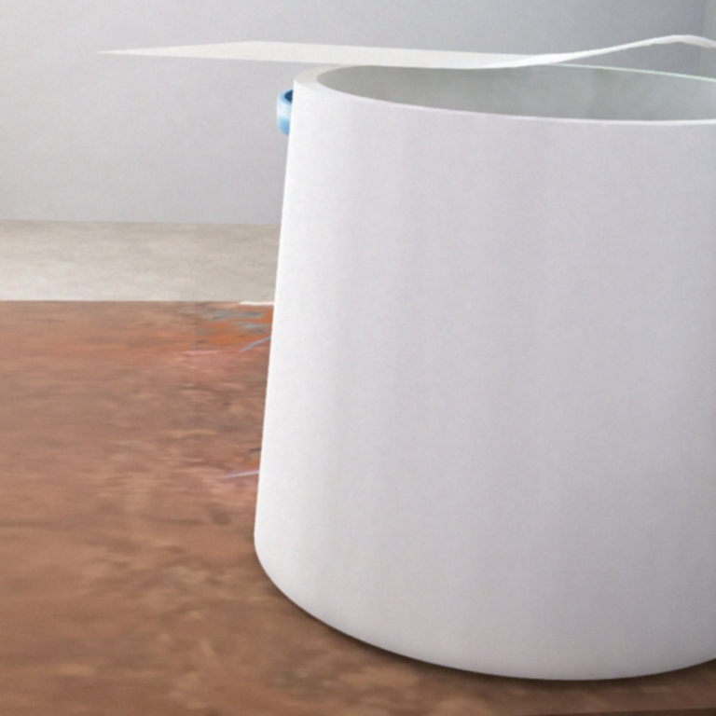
What's the camera depth reading for pixel <365, 459>?
Options: 171mm | 463mm | 281mm
Answer: 281mm
Distance of pixel <553, 126> relative to the curled white sheet located at <267, 51>?
Options: 51mm | 100mm
Answer: 100mm
Tell me which of the curled white sheet located at <267, 51> and pixel <624, 386> sits nearer to the lens.
Options: pixel <624, 386> | the curled white sheet located at <267, 51>
Answer: pixel <624, 386>
Compute the depth of pixel <643, 364> in camera coordinates.
Options: 64mm | 103mm | 165mm | 265mm
Answer: 265mm
the depth at pixel <480, 582>?
Options: 675mm | 429mm | 273mm
Answer: 273mm
need distance pixel <365, 459> to pixel <339, 507>
Options: 14mm | 28mm | 59mm | 122mm
Answer: 14mm
Distance of pixel <339, 507> from the lens?
Options: 287mm | 578mm
Answer: 287mm
